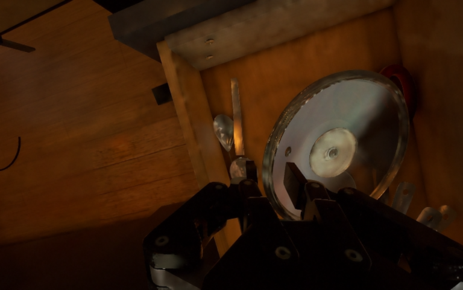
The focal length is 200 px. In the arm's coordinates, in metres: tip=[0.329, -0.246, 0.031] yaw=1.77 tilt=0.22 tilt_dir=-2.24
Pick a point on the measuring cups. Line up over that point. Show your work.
Measuring cups: at (434, 221)
Where the gripper would land: (268, 168)
Gap right in the picture: about 0.174 m
Gap up in the picture: about -0.052 m
Picture right, in the arm's axes = (cos(yaw), sin(yaw)) = (cos(1.77), sin(1.77)) = (-0.198, 0.980)
Picture up, in the arm's axes = (-sin(yaw), cos(yaw)) = (-0.980, -0.198)
Move = gap right * picture right + gap up * picture up = 0.174 * (-0.198, 0.980) + (-0.052) * (-0.980, -0.198) = (0.017, 0.181) m
Target = tip + move = (0.329, -0.246) + (0.017, 0.181) = (0.346, -0.065) m
Length of the move = sqrt(0.017^2 + 0.181^2) = 0.182 m
Lined up before moving (within 0.02 m)? 0.182 >= 0.02, so no
